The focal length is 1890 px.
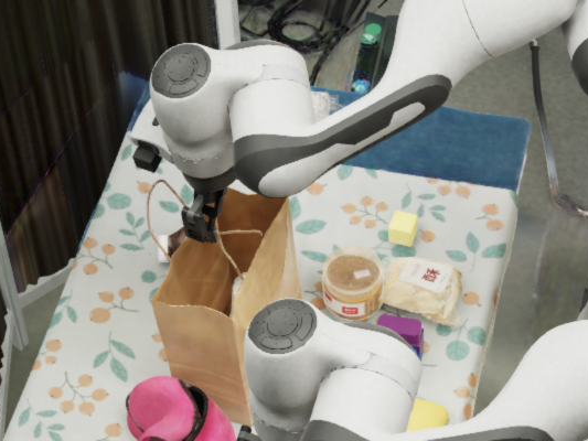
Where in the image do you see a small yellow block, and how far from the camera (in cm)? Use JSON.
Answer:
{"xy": [401, 224], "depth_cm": 270.2}

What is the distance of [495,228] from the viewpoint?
273.4 centimetres

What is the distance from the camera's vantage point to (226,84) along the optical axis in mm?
2106

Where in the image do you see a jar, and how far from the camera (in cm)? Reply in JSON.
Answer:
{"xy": [352, 313], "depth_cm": 263.0}

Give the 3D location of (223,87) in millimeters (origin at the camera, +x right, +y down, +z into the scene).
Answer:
(-79, -148, 2107)

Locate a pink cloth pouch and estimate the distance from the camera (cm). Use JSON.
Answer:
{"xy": [178, 410], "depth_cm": 244.9}

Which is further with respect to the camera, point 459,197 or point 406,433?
point 459,197

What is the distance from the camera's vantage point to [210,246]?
2519mm

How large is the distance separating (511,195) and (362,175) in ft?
0.725

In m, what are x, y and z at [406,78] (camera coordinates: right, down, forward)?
(0.121, -0.153, 2.042)

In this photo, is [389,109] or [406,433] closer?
[406,433]

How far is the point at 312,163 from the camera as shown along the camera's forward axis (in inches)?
82.04

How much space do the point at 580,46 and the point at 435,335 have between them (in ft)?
2.286

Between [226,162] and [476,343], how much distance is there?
56.8cm

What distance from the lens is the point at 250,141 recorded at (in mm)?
2083

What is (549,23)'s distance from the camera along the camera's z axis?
203.0 centimetres

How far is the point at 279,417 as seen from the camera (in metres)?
1.950

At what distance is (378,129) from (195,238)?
35.1cm

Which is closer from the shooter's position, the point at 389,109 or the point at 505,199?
the point at 389,109

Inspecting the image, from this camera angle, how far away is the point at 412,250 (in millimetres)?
2717
